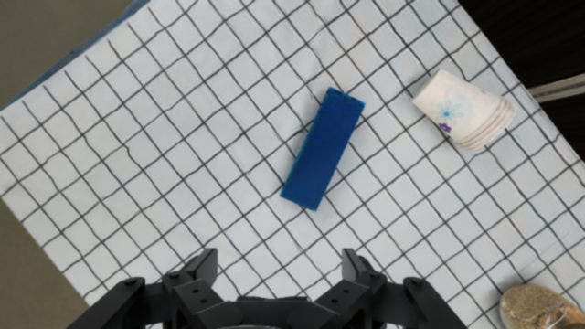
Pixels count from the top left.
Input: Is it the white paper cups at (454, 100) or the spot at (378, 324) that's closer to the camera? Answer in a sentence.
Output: The white paper cups at (454, 100) and the spot at (378, 324) differ in depth, and the closer of them is the spot at (378, 324).
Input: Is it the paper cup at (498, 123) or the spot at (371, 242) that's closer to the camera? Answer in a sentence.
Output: The paper cup at (498, 123) and the spot at (371, 242) differ in depth, and the closer of them is the paper cup at (498, 123).
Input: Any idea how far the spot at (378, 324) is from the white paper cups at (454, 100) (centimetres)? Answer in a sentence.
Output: As the crow flies, the spot at (378, 324) to the white paper cups at (454, 100) is 28.4 centimetres.
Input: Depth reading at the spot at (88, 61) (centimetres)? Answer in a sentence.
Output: The photo places the spot at (88, 61) at a depth of 35.3 centimetres.
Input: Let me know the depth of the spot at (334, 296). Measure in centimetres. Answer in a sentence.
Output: The estimated depth of the spot at (334, 296) from the camera is 9.6 centimetres.
